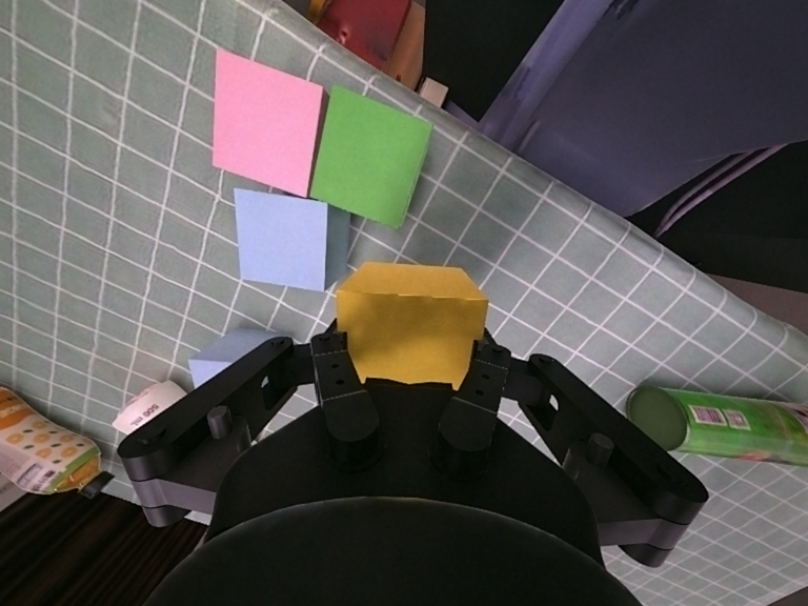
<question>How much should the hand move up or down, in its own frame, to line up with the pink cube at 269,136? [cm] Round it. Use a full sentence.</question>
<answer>In the gripper's own frame, the vertical correction needed to align with the pink cube at 269,136 is 12 centimetres up.</answer>
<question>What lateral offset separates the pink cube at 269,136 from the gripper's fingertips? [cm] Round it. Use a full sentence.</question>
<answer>The side offset from the fingertips to the pink cube at 269,136 works out to 10 centimetres to the left.</answer>
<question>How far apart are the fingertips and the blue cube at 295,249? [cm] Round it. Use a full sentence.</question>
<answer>From the end effector fingertips to the blue cube at 295,249 it is 11 centimetres.</answer>
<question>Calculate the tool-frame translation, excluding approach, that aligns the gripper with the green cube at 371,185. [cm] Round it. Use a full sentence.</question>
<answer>The in-plane displacement from the gripper axis to the green cube at 371,185 amounts to 3 centimetres to the left and 9 centimetres up.</answer>
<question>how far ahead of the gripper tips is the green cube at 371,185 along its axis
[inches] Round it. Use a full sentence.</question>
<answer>The approach-axis offset between the TCP and the green cube at 371,185 is 2 inches.</answer>
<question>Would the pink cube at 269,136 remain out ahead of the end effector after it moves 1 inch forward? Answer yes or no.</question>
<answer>yes</answer>
